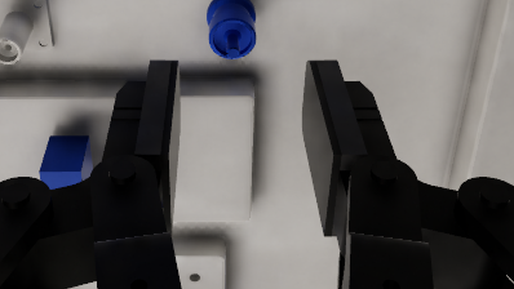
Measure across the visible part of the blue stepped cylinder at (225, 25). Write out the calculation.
True size ≈ 1.2 cm
Edge pixels: (207, 25), (254, 25)
Size in the image = 254 − 207 = 47 px
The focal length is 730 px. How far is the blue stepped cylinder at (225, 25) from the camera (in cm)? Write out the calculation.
Distance from the camera = focal length × true size ÷ size in the image = 730 × 1.2 ÷ 47 = 18.6 cm
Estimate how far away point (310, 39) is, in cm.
20.9
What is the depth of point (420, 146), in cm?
23.0
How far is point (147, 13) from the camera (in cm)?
20.5
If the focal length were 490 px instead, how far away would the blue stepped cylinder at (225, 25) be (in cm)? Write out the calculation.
Distance from the camera = focal length × true size ÷ size in the image = 490 × 1.2 ÷ 47 = 12.5 cm
